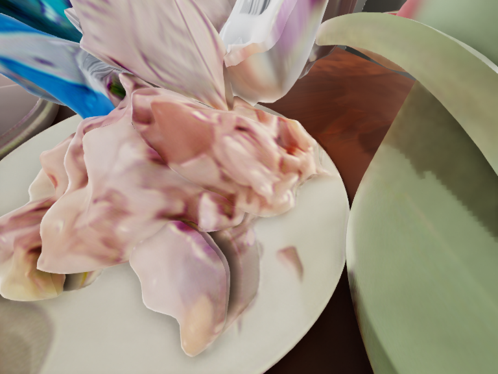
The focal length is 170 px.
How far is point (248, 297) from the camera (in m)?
0.09
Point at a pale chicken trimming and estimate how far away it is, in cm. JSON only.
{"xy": [175, 272], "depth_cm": 7.2}
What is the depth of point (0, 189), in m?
0.11
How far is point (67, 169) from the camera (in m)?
0.09
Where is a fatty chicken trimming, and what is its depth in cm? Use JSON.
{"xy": [249, 174], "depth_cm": 9.5}
